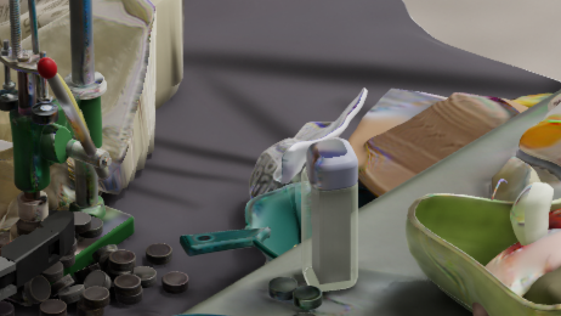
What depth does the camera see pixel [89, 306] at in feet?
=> 14.6 feet
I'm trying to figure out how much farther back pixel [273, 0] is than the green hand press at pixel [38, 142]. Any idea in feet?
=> 2.4 feet
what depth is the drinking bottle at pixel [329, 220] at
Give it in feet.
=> 13.4 feet
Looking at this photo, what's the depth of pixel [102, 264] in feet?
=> 14.8 feet
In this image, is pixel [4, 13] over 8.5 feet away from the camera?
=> yes
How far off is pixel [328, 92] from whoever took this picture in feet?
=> 16.2 feet
